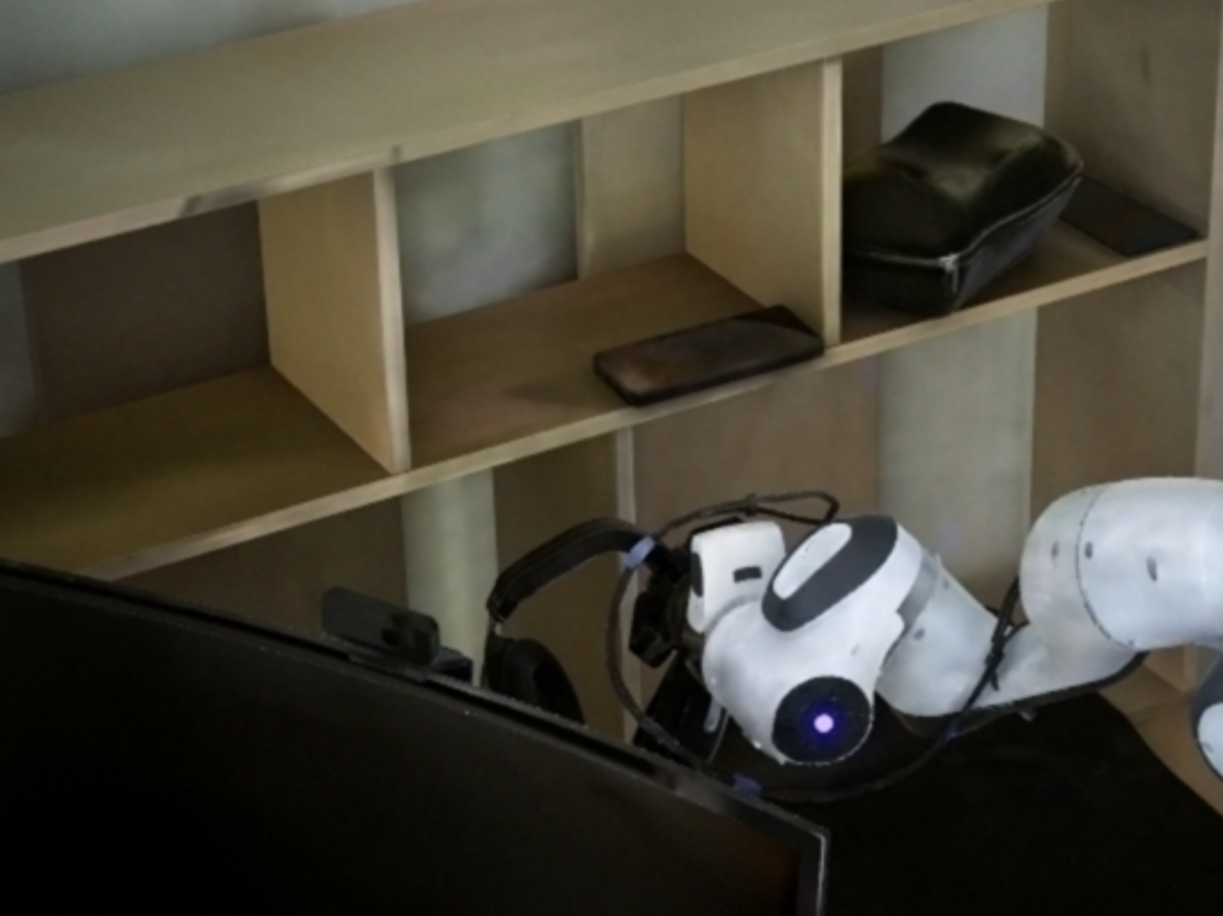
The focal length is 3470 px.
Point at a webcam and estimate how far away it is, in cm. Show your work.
Position in the image: (340, 618)
Opposite edges: (318, 614), (472, 665)
Span in pixels = sqrt((472 - 318)^2 + (665 - 614)^2) = 162 px
Physical span ≈ 11.3 cm
Depth = focal length * physical span / span in pixels = 3470 * 11.3 / 162 = 242.0 cm
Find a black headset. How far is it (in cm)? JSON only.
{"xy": [512, 676], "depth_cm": 265.3}
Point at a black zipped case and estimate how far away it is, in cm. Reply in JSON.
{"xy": [969, 193], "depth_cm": 287.4}
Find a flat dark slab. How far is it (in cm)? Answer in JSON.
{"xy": [675, 363], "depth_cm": 280.9}
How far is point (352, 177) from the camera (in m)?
2.600
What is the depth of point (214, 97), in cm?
263.9
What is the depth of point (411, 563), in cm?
308.1
